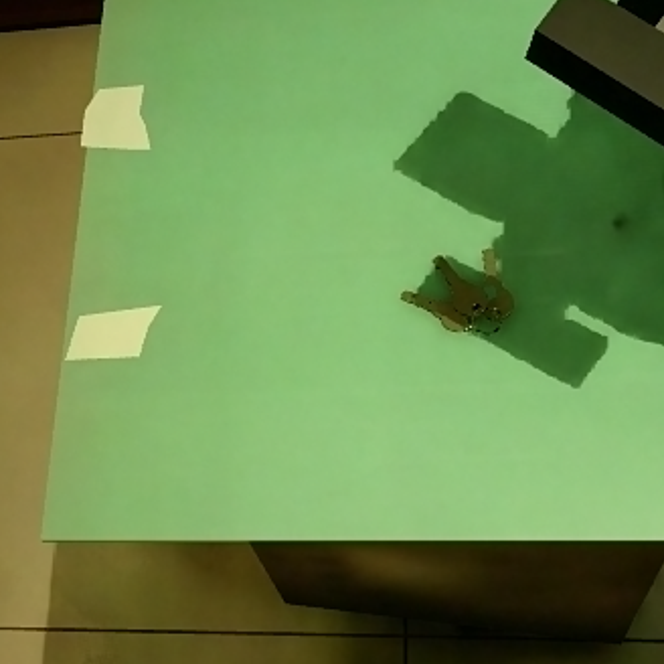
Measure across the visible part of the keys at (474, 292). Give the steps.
Actual size ≈ 4.9 cm
Edge pixels: (435, 266), (509, 315)
Size in the image = √((509 − 435)² + (315 − 266)²) = 89 px
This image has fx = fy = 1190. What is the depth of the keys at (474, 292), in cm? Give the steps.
Distance from the camera = focal length × actual size ÷ size in the image = 1190 × 4.9 ÷ 89 = 65.5 cm
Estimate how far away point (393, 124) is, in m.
0.703
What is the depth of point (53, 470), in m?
0.655
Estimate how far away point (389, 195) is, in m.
0.683
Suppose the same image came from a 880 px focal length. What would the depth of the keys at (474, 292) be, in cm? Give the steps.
Distance from the camera = focal length × actual size ÷ size in the image = 880 × 4.9 ÷ 89 = 48.4 cm
